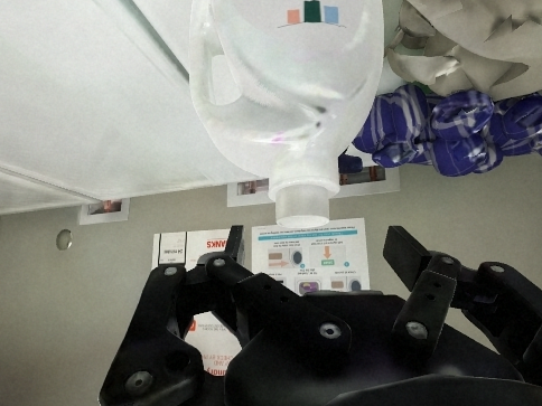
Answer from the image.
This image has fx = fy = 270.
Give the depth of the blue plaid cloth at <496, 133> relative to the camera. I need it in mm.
444 mm.
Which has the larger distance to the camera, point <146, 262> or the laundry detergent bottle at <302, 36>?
Point <146, 262>.
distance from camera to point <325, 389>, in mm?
61 mm.
